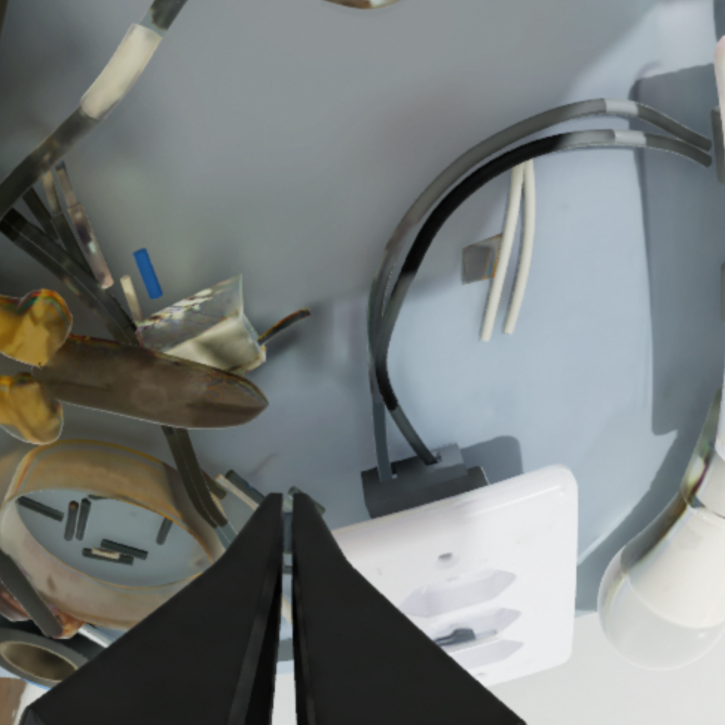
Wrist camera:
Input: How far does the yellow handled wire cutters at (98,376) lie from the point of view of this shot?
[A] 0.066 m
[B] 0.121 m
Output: [B] 0.121 m
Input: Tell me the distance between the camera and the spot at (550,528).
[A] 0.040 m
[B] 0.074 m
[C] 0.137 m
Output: [C] 0.137 m
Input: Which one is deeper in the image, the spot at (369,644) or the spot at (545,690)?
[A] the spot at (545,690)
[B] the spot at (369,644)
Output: [A] the spot at (545,690)
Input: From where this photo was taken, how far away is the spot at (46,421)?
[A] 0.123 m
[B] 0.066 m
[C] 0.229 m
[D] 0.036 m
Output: [A] 0.123 m
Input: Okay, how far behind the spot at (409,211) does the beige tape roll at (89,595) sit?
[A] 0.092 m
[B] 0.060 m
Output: [B] 0.060 m
